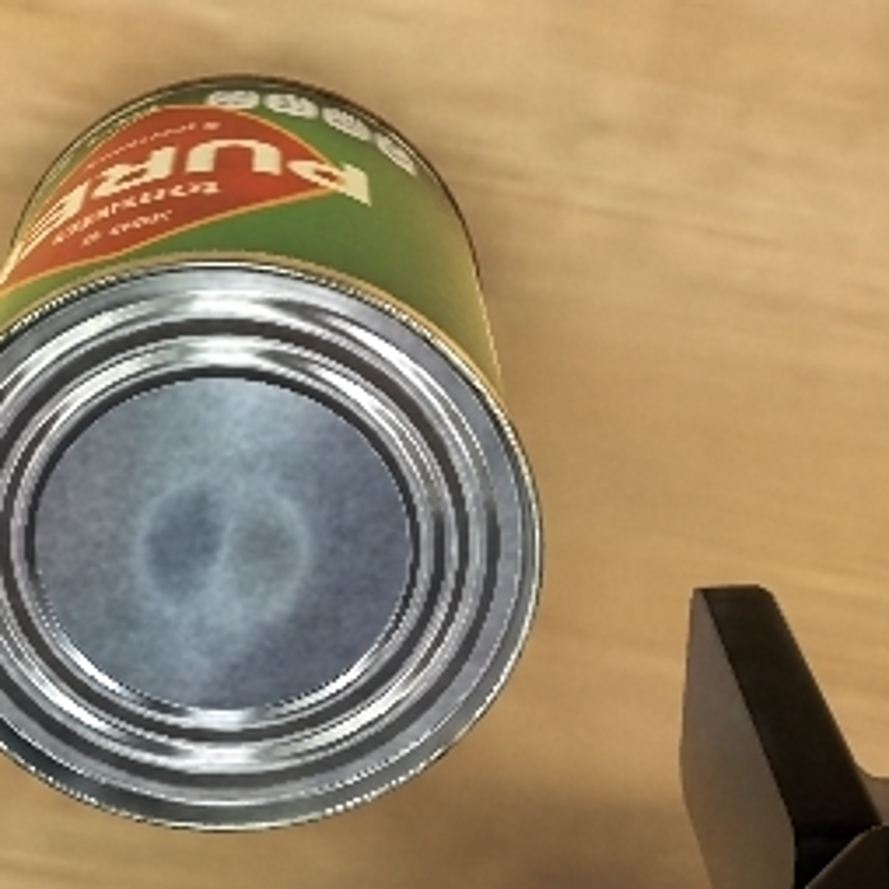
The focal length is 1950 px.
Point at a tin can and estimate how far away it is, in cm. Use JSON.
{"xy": [288, 456], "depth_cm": 20.1}
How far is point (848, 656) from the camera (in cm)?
29.4
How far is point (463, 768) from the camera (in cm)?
30.1
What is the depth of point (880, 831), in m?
0.131
